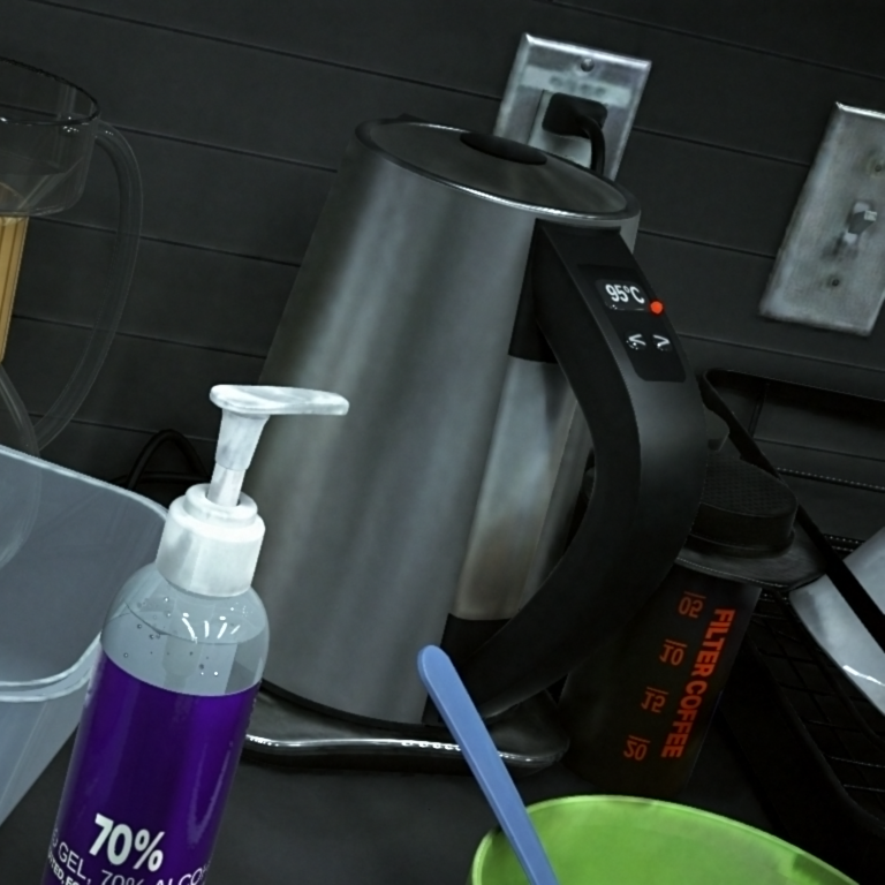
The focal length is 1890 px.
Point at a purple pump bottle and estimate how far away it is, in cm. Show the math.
Position in the image: (195, 600)
Endpoints: (106, 614), (266, 662)
Size in pixels = √((266 - 106)² + (662 - 614)²) = 167 px
Physical size ≈ 4.6 cm
Distance = focal length · physical size / size in pixels = 1890 · 4.6 / 167 = 52.1 cm
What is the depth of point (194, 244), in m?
0.878
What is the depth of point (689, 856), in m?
0.606
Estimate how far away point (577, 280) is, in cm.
68.0
